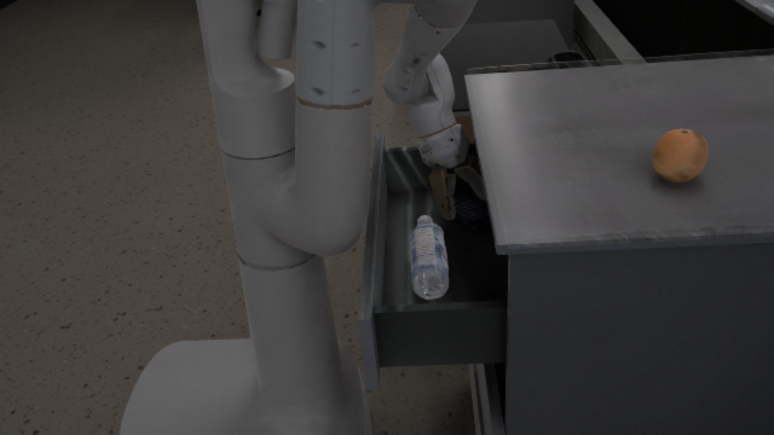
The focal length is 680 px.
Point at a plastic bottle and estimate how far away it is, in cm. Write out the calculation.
Position in the image: (432, 264)
Edges: (410, 260), (447, 258)
Apparent span = sqrt((447 - 410)^2 + (260 - 258)^2) = 37 px
Physical span ≈ 6.3 cm
Distance = focal length * physical span / apparent span = 680 * 6.3 / 37 = 115.8 cm
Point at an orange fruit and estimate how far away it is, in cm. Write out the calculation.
Position in the image: (682, 160)
Edges: (680, 129), (680, 182)
Apparent span = 182 - 129 = 53 px
Physical span ≈ 7.2 cm
Distance = focal length * physical span / apparent span = 680 * 7.2 / 53 = 92.4 cm
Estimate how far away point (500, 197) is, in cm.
95.0
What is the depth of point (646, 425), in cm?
103.1
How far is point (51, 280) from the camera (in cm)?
237.3
